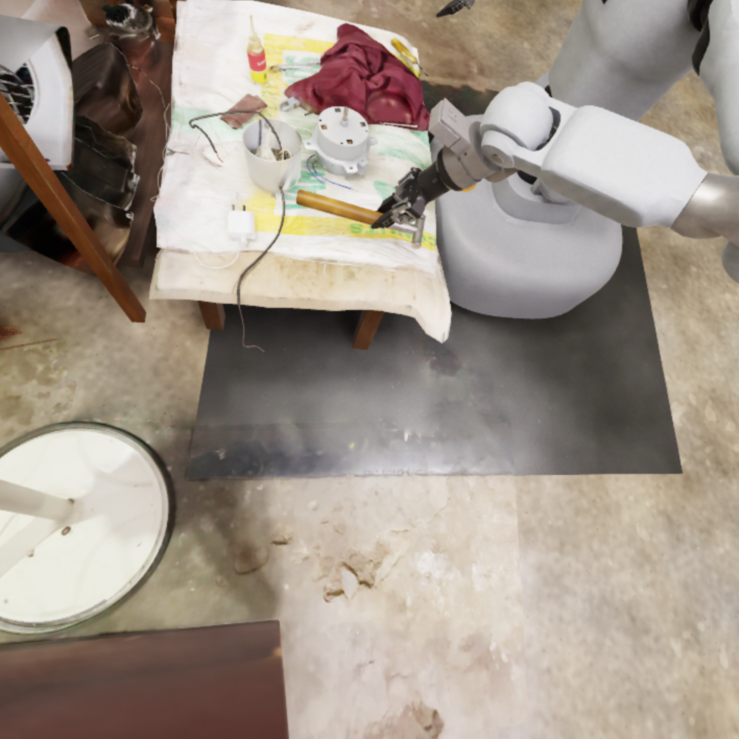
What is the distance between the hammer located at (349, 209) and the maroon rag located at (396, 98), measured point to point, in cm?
Roughly 41.6 cm
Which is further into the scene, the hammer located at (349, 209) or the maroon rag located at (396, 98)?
The maroon rag
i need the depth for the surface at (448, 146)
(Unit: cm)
Roughly 67.4 cm
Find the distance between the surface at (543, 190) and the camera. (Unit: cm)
Roughly 103.3 cm
